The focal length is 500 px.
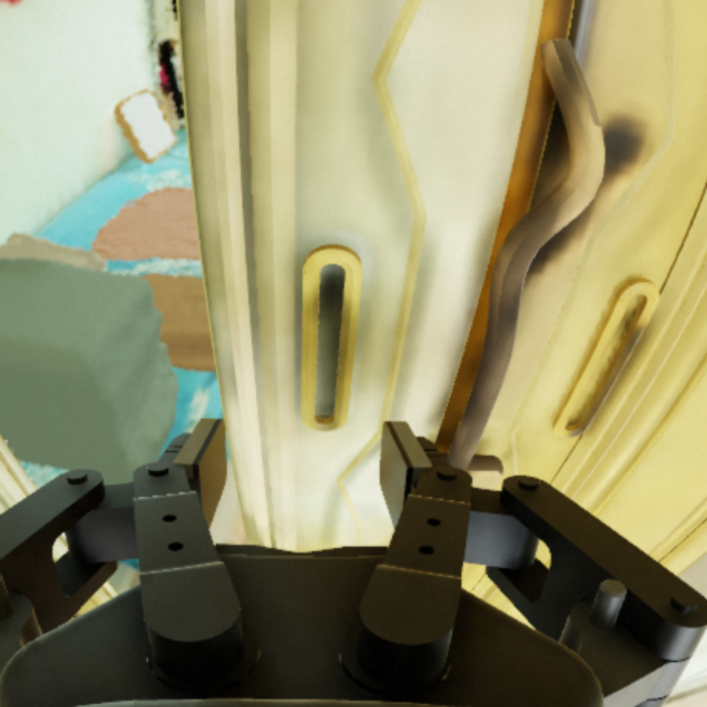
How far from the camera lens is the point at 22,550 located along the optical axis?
7.0cm

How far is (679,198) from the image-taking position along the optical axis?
0.137m

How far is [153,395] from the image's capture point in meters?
0.177

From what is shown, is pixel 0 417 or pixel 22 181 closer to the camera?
pixel 22 181

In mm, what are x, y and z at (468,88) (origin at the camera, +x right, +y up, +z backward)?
(31, 71, -119)

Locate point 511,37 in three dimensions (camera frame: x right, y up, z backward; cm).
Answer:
(4.2, 8.2, -10.8)

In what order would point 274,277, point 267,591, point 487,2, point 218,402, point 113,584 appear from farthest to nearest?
point 113,584
point 218,402
point 274,277
point 487,2
point 267,591

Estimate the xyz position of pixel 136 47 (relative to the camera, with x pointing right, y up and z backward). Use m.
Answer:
(-0.049, 0.074, -0.095)

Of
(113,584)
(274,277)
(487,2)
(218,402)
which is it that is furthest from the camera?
(113,584)

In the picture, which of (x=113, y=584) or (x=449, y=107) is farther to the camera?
(x=113, y=584)

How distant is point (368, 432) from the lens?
0.211 metres

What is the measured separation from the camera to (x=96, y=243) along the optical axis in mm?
133

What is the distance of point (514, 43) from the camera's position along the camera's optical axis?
0.110 m

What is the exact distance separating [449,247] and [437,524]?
0.095 m

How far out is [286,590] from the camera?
0.070 metres

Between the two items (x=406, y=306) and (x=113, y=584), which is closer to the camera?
(x=406, y=306)

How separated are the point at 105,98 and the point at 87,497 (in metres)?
0.096

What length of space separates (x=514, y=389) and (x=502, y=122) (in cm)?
10.8

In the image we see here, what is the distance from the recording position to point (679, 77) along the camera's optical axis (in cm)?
11.1

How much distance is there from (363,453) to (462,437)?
0.167ft

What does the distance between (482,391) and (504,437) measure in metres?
0.059

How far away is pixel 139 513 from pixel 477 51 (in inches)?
5.17

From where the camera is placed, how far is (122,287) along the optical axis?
0.144 meters
